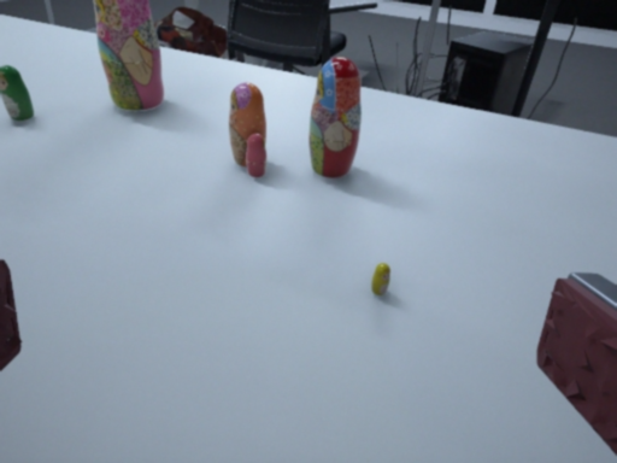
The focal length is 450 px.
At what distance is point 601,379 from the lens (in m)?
0.061

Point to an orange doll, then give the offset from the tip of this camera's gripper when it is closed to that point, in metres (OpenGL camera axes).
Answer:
(254,121), offset (-0.054, 0.132, -0.408)

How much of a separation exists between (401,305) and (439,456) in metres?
0.119

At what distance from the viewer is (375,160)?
549 millimetres

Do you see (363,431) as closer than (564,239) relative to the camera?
Yes

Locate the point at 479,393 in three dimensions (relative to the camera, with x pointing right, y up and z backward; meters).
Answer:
(0.111, -0.106, -0.292)

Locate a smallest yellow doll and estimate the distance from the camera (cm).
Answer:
(380, 279), 34.8 cm

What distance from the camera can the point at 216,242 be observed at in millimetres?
403

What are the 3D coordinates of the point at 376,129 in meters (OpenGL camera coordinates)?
(0.095, 0.142, -0.625)

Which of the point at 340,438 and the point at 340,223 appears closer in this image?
the point at 340,438

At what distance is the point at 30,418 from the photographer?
262 mm

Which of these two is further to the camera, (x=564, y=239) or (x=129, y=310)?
(x=564, y=239)

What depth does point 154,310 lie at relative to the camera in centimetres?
33.5

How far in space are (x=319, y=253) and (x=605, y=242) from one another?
0.282m

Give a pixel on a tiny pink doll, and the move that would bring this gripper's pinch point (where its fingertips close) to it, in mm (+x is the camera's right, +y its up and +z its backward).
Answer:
[254,151], offset (-54, 99, -405)

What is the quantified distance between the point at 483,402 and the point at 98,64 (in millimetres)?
803

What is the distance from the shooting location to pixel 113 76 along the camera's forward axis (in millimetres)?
598

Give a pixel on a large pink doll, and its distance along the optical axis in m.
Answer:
(125, 39), 0.569 m

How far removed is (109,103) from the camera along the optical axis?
2.133 feet

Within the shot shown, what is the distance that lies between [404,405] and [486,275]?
15.8cm

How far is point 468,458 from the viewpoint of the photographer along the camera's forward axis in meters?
0.257
